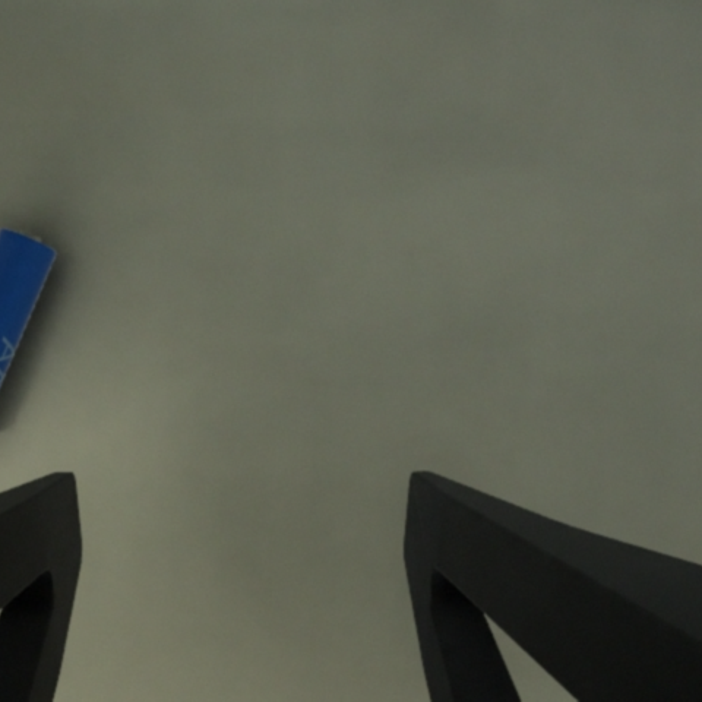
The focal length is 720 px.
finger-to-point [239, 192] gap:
9.7 centimeters.
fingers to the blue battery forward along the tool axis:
6.9 centimeters.
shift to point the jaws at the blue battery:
Left: 5.6 centimeters, up: 0.8 centimeters.
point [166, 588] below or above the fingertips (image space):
Below.
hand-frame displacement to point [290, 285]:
Right: 1.1 centimeters, up: 1.0 centimeters, forward: 8.1 centimeters.
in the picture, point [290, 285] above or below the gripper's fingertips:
Above.
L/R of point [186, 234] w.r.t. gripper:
Left.
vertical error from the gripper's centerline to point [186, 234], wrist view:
Up: 2.1 centimeters.
